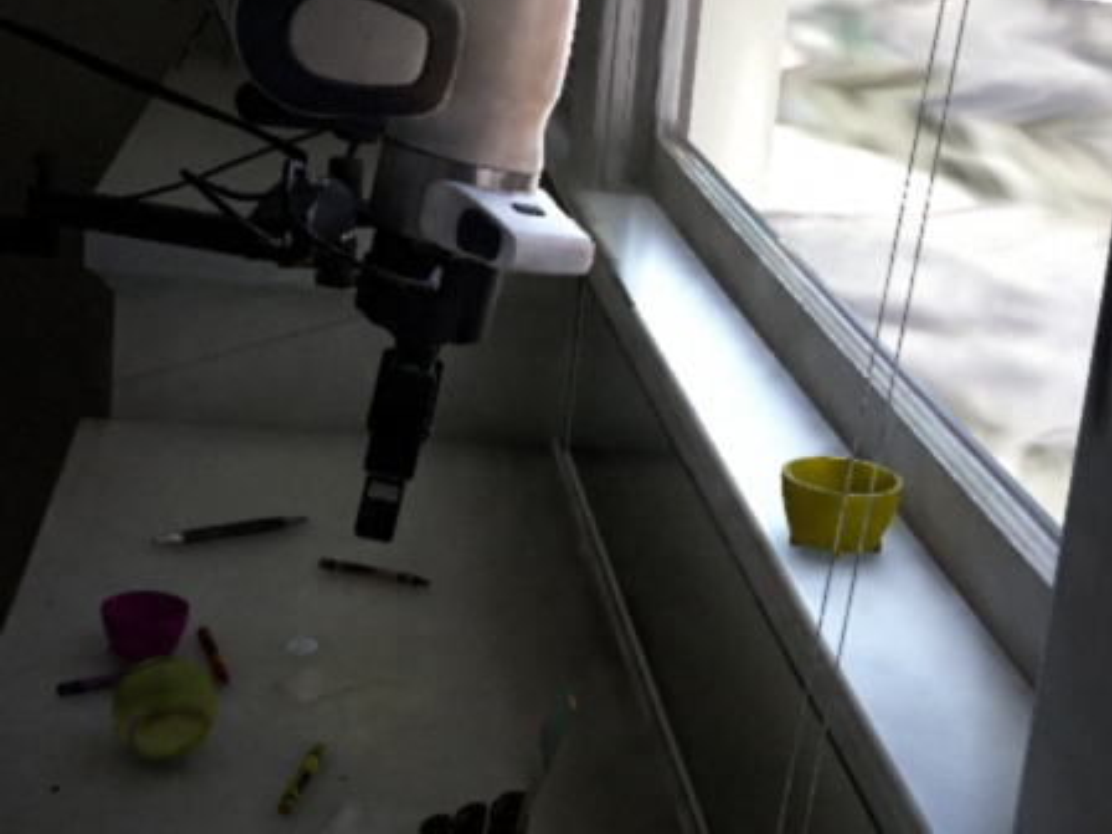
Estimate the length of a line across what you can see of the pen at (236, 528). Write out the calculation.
Real span ~ 13.5 cm
Edges: (151, 542), (307, 518)
Span in pixels = sqrt((307 - 151)**2 + (542 - 518)**2) = 158 px
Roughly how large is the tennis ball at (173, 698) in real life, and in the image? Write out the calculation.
Real span ~ 6.4 cm
Edges: (126, 745), (202, 670)
Span in pixels = sqrt((202 - 126)**2 + (745 - 670)**2) = 107 px
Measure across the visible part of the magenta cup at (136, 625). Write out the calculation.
Real span ~ 5.8 cm
Edges: (104, 634), (188, 613)
Span in pixels = sqrt((188 - 104)**2 + (634 - 613)**2) = 87 px
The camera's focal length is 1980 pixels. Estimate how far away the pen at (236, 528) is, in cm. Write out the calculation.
Depth = focal length * real span / span in pixels = 1980 * 13.5 / 158 = 169.2 cm
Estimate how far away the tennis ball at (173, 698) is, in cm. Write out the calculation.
Depth = focal length * real span / span in pixels = 1980 * 6.4 / 107 = 118.4 cm
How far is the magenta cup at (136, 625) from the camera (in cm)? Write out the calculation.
Depth = focal length * real span / span in pixels = 1980 * 5.8 / 87 = 132.0 cm
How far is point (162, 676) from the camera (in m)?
1.239
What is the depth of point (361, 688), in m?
1.397
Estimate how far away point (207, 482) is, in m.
1.753
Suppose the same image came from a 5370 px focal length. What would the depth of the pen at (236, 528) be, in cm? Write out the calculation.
Depth = focal length * real span / span in pixels = 5370 * 13.5 / 158 = 458.8 cm
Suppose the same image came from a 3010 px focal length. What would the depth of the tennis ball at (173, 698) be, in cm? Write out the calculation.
Depth = focal length * real span / span in pixels = 3010 * 6.4 / 107 = 180.0 cm
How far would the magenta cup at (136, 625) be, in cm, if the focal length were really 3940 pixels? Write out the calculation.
Depth = focal length * real span / span in pixels = 3940 * 5.8 / 87 = 262.7 cm
